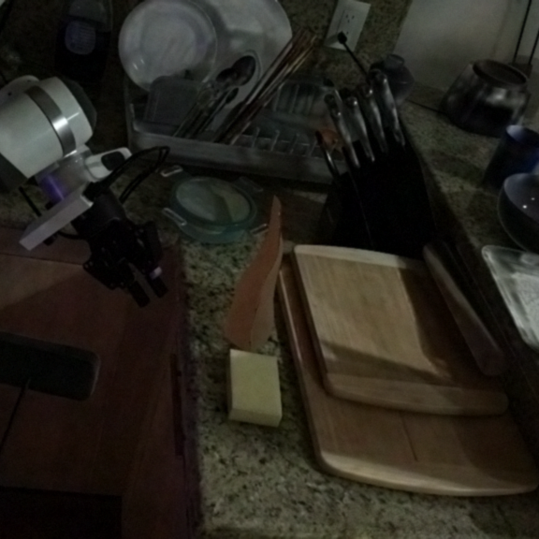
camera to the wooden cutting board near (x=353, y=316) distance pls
roughly 125.3 centimetres
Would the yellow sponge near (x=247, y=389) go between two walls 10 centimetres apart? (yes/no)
yes
